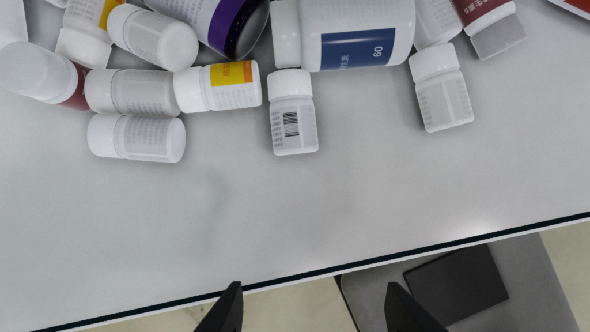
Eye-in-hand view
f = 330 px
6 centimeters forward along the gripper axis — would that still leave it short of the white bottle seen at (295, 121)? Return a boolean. true
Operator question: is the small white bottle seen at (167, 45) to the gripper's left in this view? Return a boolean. true
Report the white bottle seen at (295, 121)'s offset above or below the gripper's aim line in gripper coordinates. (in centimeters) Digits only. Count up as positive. 2.6
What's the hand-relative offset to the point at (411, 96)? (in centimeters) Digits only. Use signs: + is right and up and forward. 7.7, 3.1, 15.0
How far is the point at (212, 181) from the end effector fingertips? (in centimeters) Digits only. 13.9
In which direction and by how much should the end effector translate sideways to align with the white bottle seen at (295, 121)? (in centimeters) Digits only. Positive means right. -0.6
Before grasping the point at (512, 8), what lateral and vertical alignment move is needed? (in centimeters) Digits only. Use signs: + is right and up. 13.2, 8.9
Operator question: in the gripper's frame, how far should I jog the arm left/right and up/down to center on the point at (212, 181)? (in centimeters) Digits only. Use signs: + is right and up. -6.6, -2.3
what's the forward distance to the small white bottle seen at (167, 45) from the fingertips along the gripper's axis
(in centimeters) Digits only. 11.8
